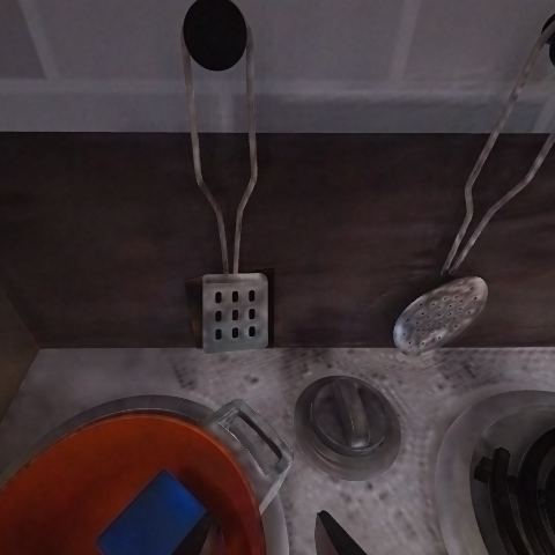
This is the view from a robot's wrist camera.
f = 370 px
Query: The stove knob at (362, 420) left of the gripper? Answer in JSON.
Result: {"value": false}
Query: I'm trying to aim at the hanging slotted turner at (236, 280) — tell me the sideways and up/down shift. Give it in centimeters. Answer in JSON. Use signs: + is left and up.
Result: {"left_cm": 1.3, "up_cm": 3.1}
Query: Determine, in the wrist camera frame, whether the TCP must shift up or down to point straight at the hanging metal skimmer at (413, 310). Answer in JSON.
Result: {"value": "up"}
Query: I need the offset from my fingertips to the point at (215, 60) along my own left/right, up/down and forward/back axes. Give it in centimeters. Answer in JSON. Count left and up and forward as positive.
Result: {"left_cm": 1.4, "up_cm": 11.7, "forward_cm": 5.7}
